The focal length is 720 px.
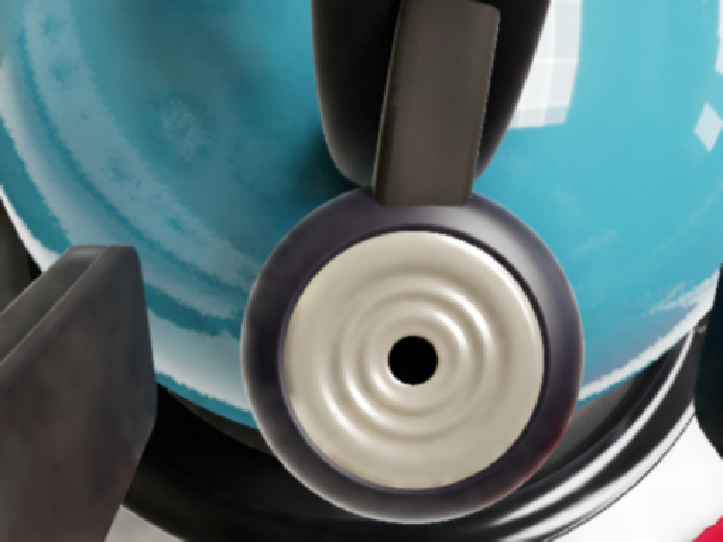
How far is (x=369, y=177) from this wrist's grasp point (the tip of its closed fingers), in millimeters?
31

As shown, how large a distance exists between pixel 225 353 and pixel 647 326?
0.080 metres

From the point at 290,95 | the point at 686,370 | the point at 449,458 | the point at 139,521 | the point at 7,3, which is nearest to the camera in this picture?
the point at 449,458

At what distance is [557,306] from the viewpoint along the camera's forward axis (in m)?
0.075

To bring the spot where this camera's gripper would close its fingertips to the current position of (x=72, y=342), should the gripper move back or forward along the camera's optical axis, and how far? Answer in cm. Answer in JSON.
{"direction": "back", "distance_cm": 2.6}

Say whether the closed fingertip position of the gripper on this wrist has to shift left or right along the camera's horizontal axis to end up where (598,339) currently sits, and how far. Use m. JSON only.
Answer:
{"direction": "right", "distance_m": 0.037}

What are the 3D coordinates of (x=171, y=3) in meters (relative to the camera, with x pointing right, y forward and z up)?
(-0.032, 0.119, 0.044)

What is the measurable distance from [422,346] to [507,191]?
0.048 metres

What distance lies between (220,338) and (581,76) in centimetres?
7.6

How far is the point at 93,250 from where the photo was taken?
7.1 cm

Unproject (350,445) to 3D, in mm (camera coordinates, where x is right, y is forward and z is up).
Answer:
(-1, 75, -18)

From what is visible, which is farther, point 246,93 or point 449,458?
point 246,93

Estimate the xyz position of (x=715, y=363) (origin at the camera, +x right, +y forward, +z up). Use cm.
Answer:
(3.8, 7.7, -1.0)

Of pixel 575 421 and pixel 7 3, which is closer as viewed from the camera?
pixel 7 3

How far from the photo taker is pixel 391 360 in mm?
77

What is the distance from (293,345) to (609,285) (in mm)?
73

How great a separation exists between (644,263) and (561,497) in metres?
0.092

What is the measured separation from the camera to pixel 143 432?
0.076 m

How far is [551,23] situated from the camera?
11.7cm

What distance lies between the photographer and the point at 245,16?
11.6 cm

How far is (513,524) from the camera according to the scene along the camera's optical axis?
0.191 metres

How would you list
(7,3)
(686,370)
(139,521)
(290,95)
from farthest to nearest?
(686,370), (139,521), (7,3), (290,95)

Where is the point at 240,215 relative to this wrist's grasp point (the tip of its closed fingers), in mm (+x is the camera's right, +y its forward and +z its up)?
(-27, 35, 13)

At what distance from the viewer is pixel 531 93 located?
0.379 ft

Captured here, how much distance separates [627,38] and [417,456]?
0.274ft

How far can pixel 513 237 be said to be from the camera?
7.5cm
